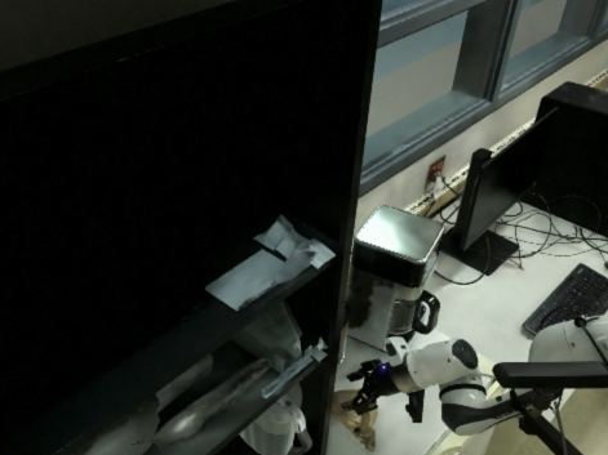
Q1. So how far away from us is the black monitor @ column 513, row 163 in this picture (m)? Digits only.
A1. 2.08

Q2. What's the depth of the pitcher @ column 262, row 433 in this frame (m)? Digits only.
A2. 1.48

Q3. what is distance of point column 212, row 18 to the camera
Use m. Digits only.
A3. 0.63

